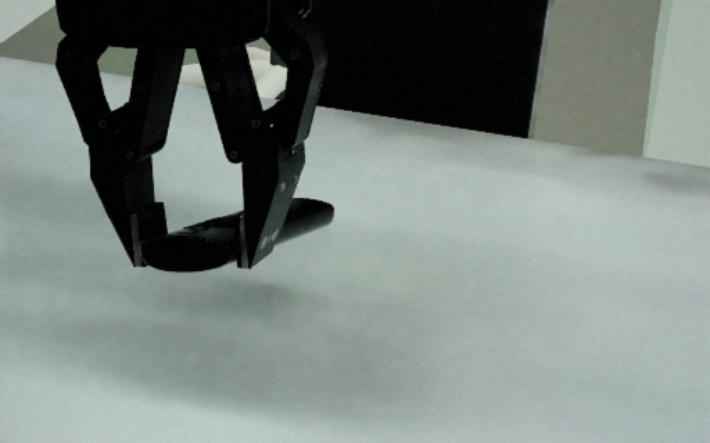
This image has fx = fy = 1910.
Q: What distance is the black remote control @ 211,248 from the camera at?
A) 28.5 inches
B) 18.3 inches
C) 44.5 inches
D) 11.7 inches
A: A) 28.5 inches
Q: Compute the depth of pixel 286,49 in camera coordinates.
A) 15.4 inches
B) 28.1 inches
C) 51.3 inches
D) 8.5 inches
A: B) 28.1 inches
Q: camera distance: pixel 531,42 less than pixel 228,126?
A) Yes
B) No
A: B) No
Q: Tell me the distance from the viewpoint to pixel 312,79.
A) 28.3 inches
B) 183.1 inches
C) 98.3 inches
D) 52.7 inches
A: A) 28.3 inches
